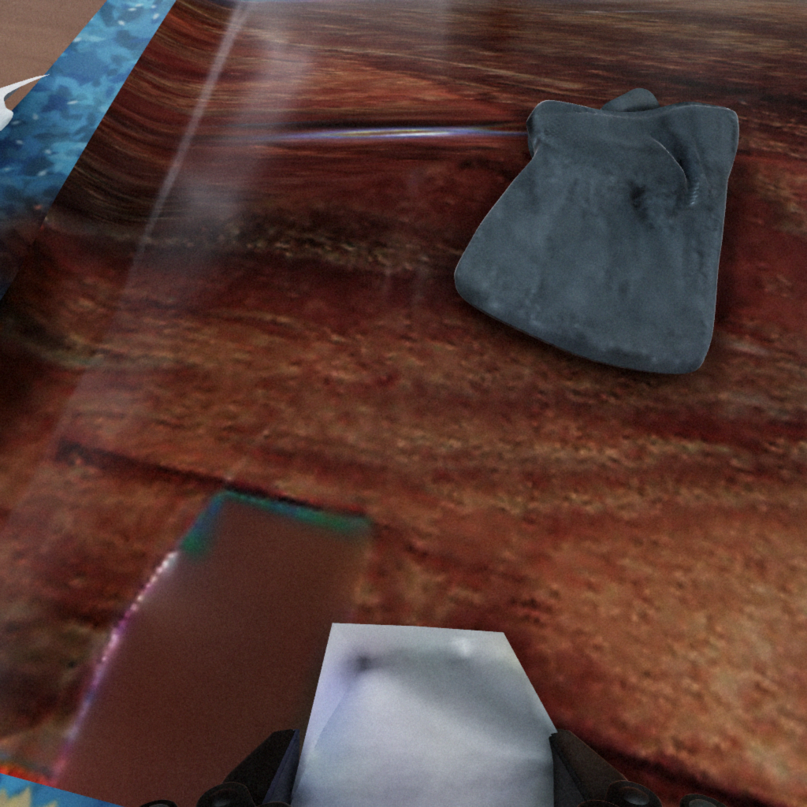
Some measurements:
1. From the wrist cam's point of view, where is the dark grey pouch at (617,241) relative to the gripper's aim, horizontally and vertically, in centimetres?
Shift 10.2 cm right and 19.5 cm up.
2. Forward gap along the gripper's pointing direction between gripper tips and the dark grey pouch, in centimetres?
7.8 cm from the fingertips.
